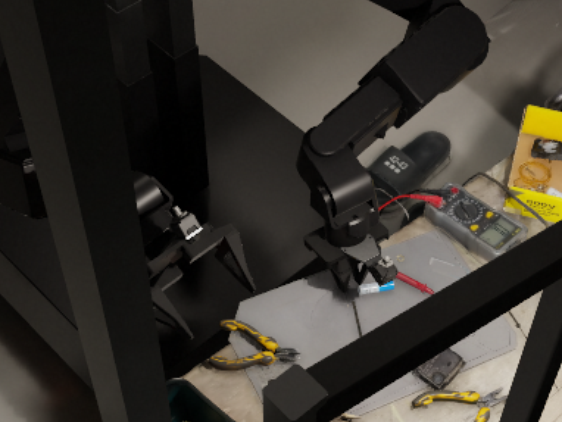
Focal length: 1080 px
Input: Please report the distance between the lens and the small yellow black pliers near (x=470, y=399).
Output: 1.40 metres
Input: I'm trying to figure out how much farther back pixel (x=546, y=11) is than the grey multimeter near (x=489, y=243). Any idea?
Output: 1.23 metres
Input: I'm trying to tell which is farther from the camera, pixel (x=161, y=38) or the yellow black diagonal cutters near (x=267, y=346).
Output: Pixel (x=161, y=38)
Input: How far away does pixel (x=349, y=134) sit from the point where this was shot?
Output: 1.41 metres
Input: Of pixel (x=431, y=162) and pixel (x=481, y=219), is the latter farther from the camera? True or false?
Output: False
Input: How far away does pixel (x=492, y=109) sit from the point where this was shot?
Output: 2.54 metres
